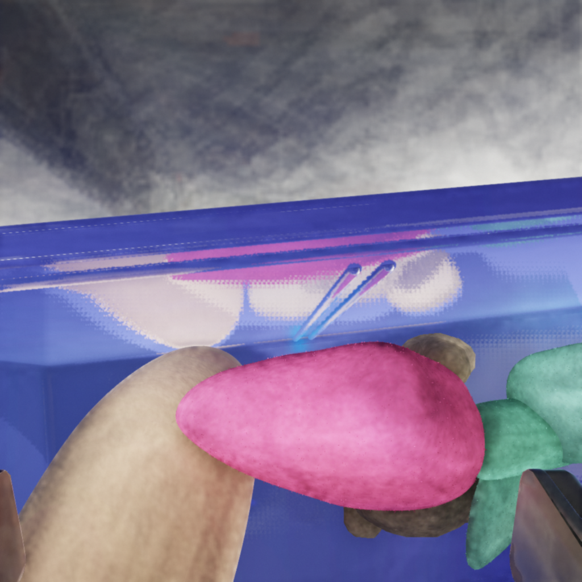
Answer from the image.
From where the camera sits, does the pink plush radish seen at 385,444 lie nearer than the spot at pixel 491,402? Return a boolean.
True
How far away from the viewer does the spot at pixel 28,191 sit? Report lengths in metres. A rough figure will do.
0.09 m
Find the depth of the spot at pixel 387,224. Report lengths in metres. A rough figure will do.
0.07 m
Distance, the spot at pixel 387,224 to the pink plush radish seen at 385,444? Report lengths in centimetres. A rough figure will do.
5 cm
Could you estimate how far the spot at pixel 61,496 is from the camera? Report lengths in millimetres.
123 mm
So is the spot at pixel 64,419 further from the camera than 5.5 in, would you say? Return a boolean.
True
